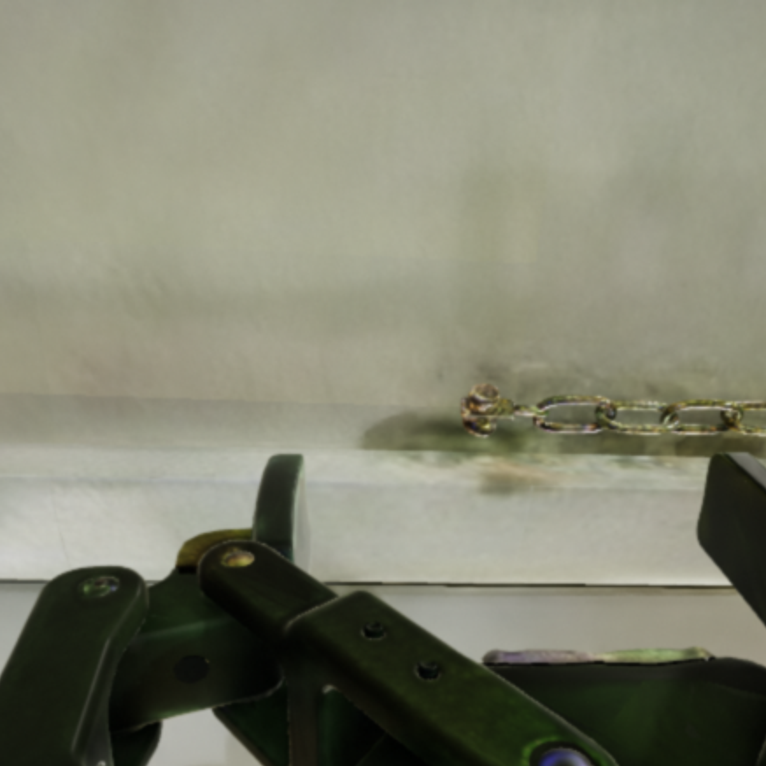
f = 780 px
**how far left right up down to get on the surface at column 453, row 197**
0.5 cm left and 5.2 cm up to line up with the surface at column 453, row 197.

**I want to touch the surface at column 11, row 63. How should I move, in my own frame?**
Looks like 11.2 cm left, 8.4 cm up and 5.1 cm forward.

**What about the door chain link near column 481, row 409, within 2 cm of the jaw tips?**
No

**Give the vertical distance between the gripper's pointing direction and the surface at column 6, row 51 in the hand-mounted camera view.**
Offset is 8.6 cm up.

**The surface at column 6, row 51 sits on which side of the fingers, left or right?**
Left.

